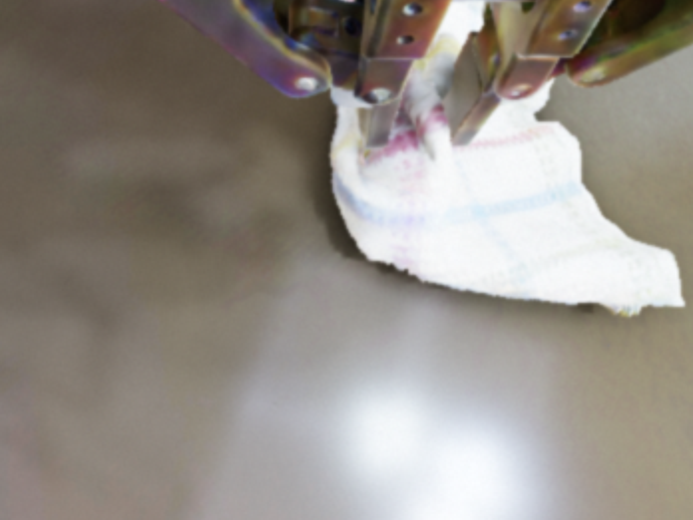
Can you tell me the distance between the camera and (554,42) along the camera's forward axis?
0.093m

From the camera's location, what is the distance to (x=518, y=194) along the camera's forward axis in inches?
8.11

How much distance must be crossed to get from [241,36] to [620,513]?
210 millimetres

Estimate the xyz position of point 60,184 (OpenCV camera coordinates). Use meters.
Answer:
(-0.103, -0.028, 0.175)

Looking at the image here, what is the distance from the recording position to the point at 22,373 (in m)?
0.161

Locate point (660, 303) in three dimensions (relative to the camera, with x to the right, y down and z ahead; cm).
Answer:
(12.0, 1.5, 19.1)

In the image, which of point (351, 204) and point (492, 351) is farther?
point (492, 351)

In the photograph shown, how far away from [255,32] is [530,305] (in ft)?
0.519

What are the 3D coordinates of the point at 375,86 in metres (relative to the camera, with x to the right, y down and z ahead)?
(0.007, -0.043, 0.118)

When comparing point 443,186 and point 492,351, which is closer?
point 443,186

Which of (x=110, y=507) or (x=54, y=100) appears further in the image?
(x=54, y=100)

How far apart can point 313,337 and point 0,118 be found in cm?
13.9

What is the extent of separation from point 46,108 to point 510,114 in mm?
191

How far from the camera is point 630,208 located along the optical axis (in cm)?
22.7

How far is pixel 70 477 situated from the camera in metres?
0.158

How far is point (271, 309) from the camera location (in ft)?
0.597

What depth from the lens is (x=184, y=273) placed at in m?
0.178

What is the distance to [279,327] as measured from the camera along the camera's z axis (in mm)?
181

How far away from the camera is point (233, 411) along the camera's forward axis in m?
0.172

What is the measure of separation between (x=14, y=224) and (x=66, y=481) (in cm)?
8.5

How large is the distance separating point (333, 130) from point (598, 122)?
0.438 ft
